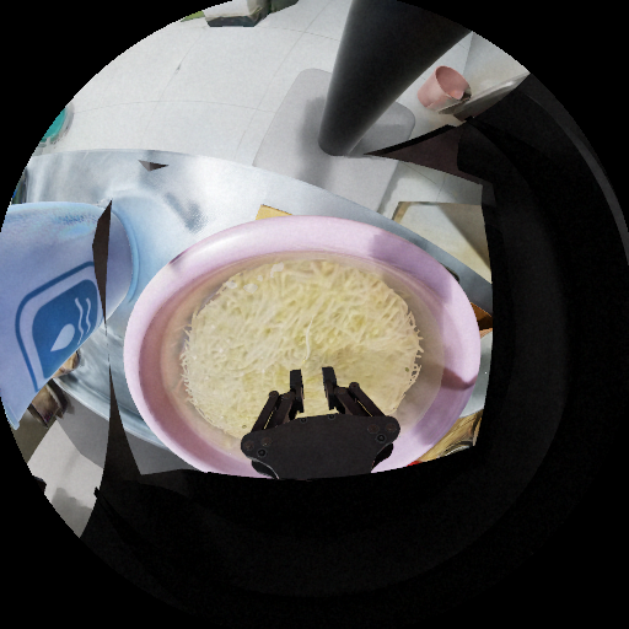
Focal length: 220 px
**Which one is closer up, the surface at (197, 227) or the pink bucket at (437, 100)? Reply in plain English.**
The surface at (197, 227) is in front.

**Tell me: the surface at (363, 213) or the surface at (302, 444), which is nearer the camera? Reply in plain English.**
The closer one is the surface at (302, 444).

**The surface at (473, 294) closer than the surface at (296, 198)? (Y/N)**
N.

